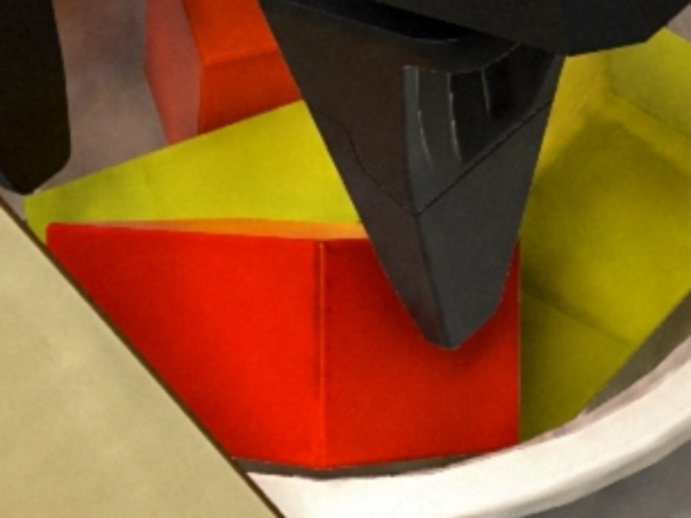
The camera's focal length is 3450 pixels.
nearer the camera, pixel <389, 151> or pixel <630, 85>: Pixel <389, 151>.
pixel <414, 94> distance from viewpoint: 15.0 inches.
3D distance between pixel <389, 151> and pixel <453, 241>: 1.1 inches.
